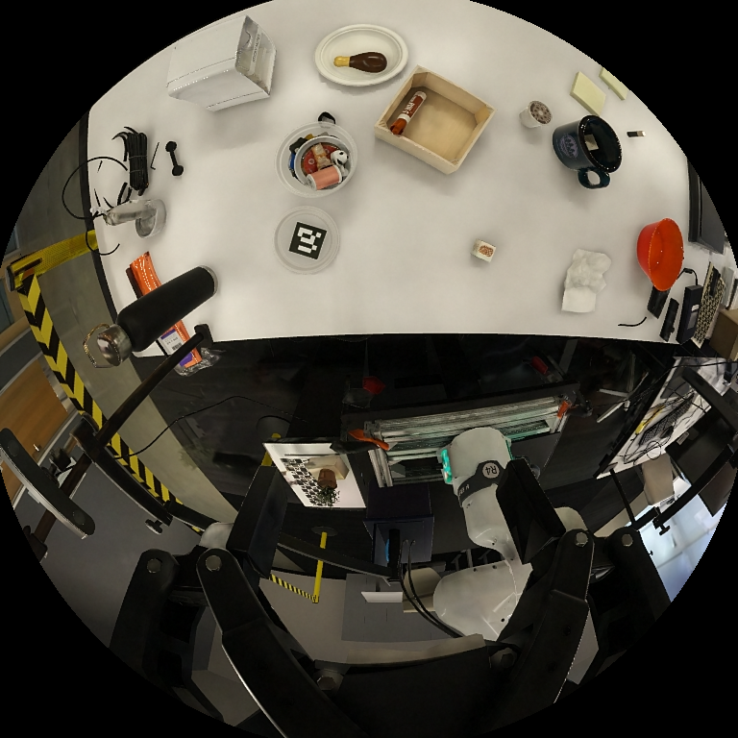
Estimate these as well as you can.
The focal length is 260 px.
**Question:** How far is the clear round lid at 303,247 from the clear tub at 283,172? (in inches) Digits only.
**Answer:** 5.5

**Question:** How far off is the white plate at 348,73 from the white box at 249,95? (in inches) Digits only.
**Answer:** 6.4

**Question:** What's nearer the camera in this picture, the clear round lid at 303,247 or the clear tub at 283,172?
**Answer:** clear tub

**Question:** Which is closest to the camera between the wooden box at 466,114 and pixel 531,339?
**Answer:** wooden box at 466,114

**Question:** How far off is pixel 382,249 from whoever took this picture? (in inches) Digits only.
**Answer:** 16.3

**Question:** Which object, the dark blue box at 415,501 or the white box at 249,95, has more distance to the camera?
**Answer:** dark blue box

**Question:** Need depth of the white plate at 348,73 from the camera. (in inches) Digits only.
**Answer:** 9.0

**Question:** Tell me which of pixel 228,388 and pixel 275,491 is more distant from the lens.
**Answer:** pixel 228,388

